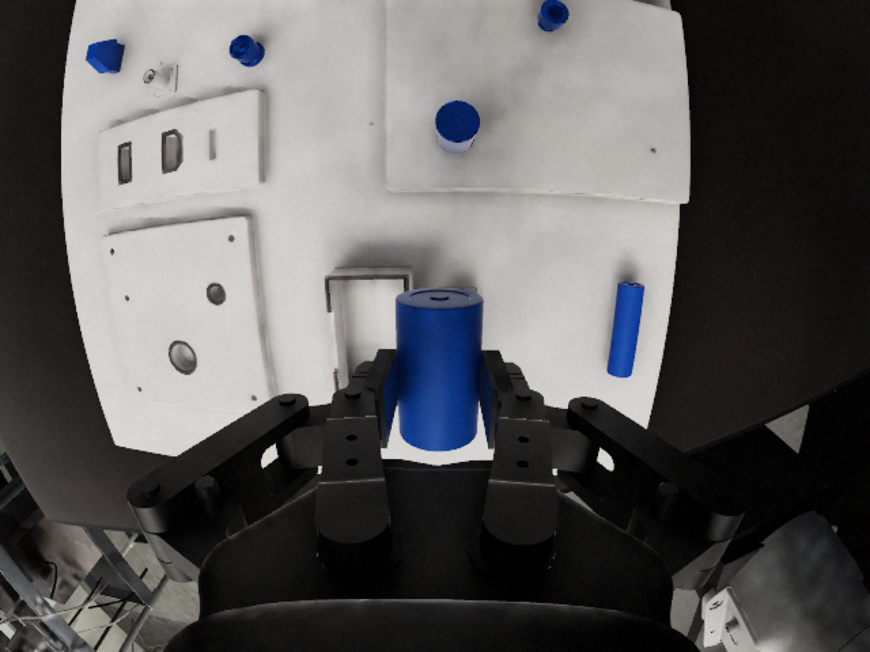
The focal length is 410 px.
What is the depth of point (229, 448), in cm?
8.5
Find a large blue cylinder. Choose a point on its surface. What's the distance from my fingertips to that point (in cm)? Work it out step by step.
Where the fingertips would meet: pixel (438, 379), depth: about 15.4 cm
Large blue cylinder: pixel (434, 344), depth: about 14.0 cm
Ahead = object depth - fingertip depth = 14.0 - 15.4 = -1.4 cm
Right of the fingertips: about -0.2 cm
Down from the fingertips: about -1.4 cm
Total distance = sqrt(ahead^2 + right^2 + down^2) = sqrt((-1.4)^2 + (-0.2)^2 + (-1.4)^2) = 2.0 cm
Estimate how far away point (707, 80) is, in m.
0.17
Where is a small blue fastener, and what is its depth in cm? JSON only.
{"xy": [559, 14], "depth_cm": 13.9}
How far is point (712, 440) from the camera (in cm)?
23.8
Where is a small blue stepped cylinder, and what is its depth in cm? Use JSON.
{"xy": [253, 50], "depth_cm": 15.6}
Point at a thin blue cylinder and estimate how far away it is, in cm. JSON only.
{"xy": [632, 303], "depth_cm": 18.8}
